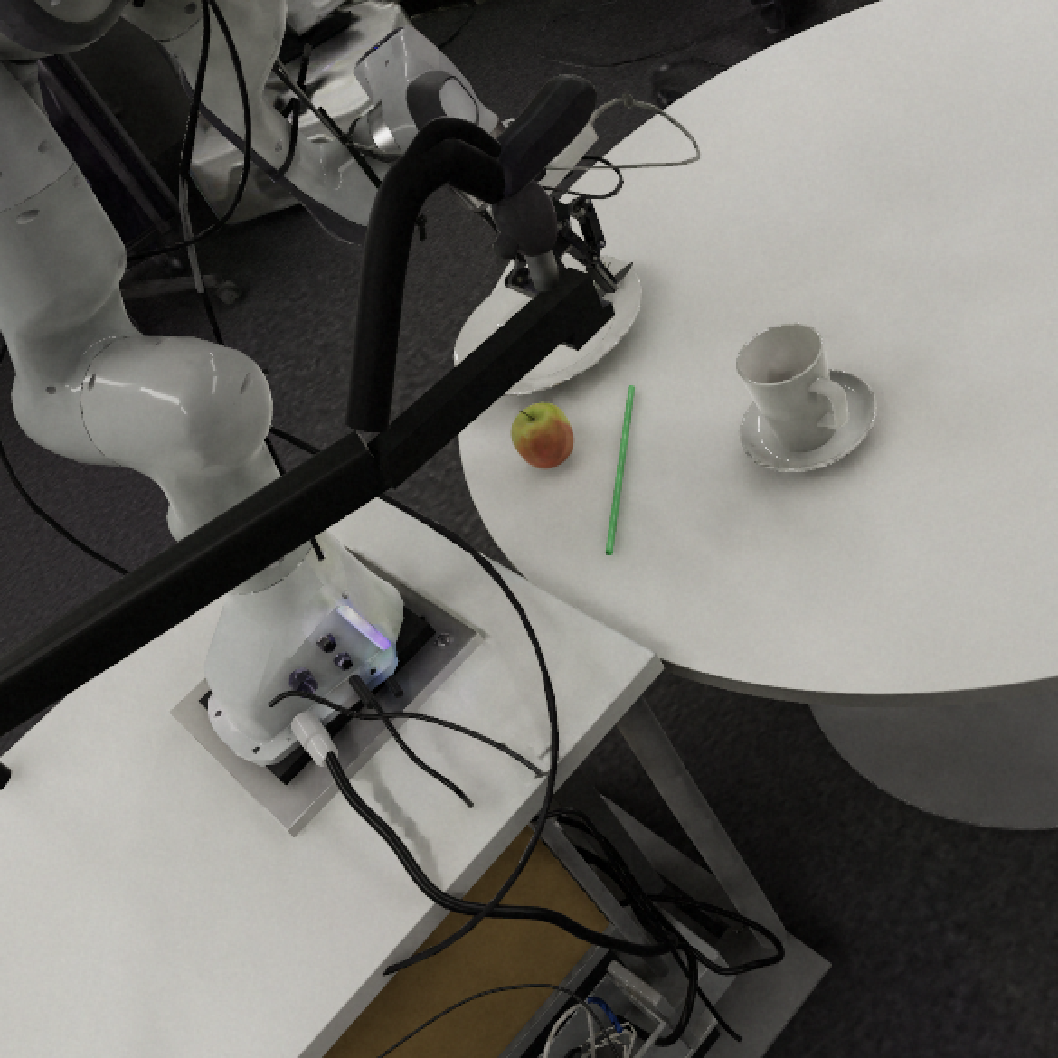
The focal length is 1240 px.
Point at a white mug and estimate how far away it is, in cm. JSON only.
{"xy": [796, 406], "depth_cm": 119.9}
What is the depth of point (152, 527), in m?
2.974
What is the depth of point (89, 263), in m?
0.923
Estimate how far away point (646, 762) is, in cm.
130.4
